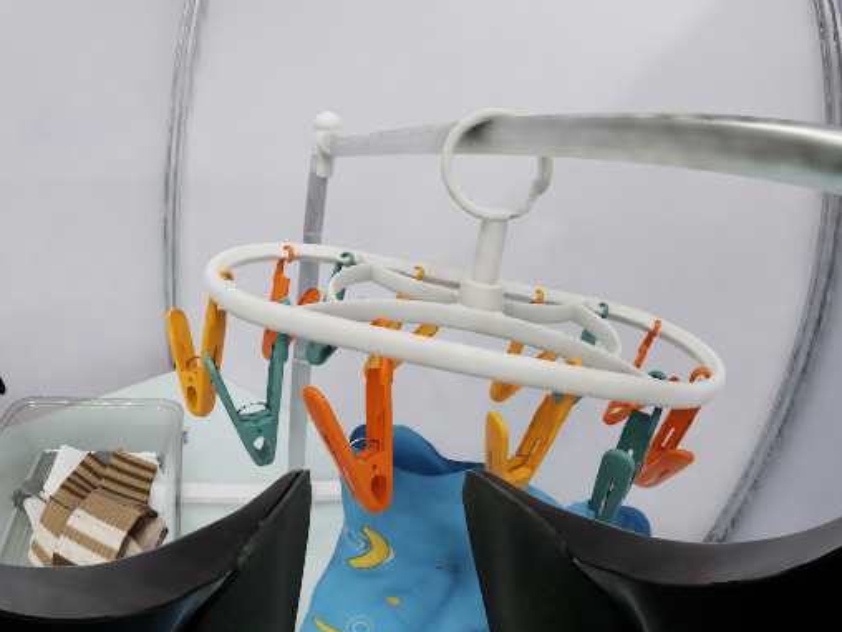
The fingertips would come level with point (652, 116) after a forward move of 5.7 centimeters.
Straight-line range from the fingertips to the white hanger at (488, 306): 12.2 centimeters.
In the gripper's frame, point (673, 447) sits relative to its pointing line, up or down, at 7.5 centimeters down.
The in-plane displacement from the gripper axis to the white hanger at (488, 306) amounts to 5.5 centimeters right and 1.9 centimeters down.
